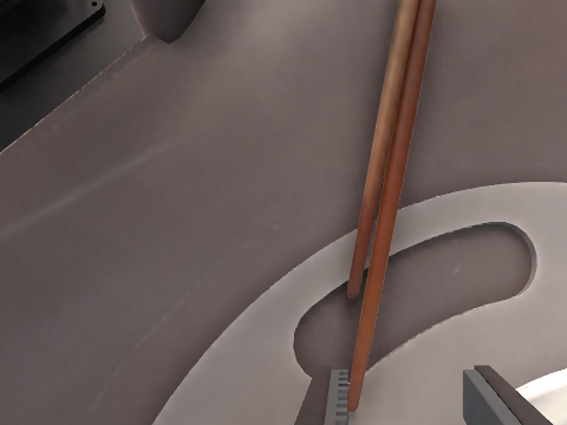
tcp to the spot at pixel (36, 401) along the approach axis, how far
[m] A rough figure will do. Something like 0.04 metres.
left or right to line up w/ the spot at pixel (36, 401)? I'd say left.
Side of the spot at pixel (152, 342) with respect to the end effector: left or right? Easy: left.
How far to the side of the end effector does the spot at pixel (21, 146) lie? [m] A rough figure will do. 0.12 metres left, roughly.
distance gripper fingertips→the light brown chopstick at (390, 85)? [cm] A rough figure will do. The gap is 12 centimetres.
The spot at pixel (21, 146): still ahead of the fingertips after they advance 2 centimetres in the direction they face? yes
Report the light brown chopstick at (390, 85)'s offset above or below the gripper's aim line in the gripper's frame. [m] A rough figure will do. The gripper should go 0.09 metres up.
